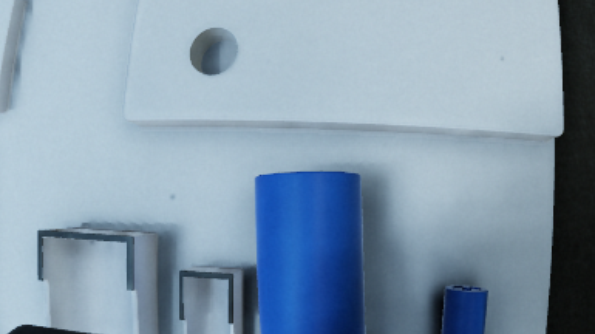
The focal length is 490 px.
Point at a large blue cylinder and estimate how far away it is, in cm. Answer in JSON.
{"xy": [312, 333], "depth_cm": 13.4}
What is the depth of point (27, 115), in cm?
16.3
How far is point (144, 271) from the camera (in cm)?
15.4
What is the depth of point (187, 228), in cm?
16.6
